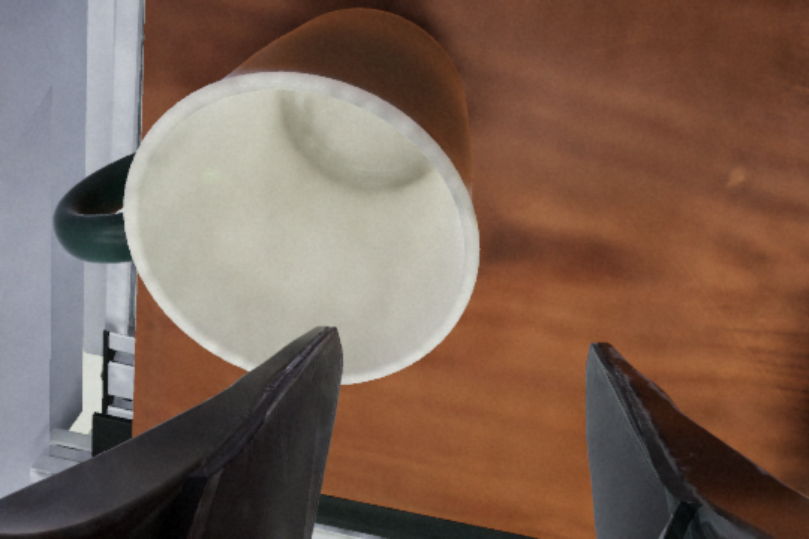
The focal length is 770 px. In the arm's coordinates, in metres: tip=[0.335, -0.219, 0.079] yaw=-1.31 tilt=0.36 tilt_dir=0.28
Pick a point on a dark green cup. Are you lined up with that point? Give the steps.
Dark green cup: pixel (325, 157)
Going straight down, the gripper lands at: (468, 222)
Error right in the picture ≈ -0.058 m
Error up in the picture ≈ -0.029 m, ignoring height (the point only appears above the landing spot because of the viewpoint)
Picture right, in the arm's axes = (cos(yaw), sin(yaw)) = (cos(-1.31), sin(-1.31)) = (0.258, -0.966)
Picture up, in the arm's axes = (-sin(yaw), cos(yaw)) = (0.966, 0.258)
Move = error right × picture right + error up × picture up = -0.058 × (0.258, -0.966) + (-0.029) × (0.966, 0.258) = (-0.043, 0.049) m
New position = tip + move = (0.335, -0.219) + (-0.043, 0.049) = (0.292, -0.170) m
Length of the move = √((-0.043)² + 0.049²) = 0.065 m
Lined up (within 0.02 m)? 0.065 ≥ 0.02, so no
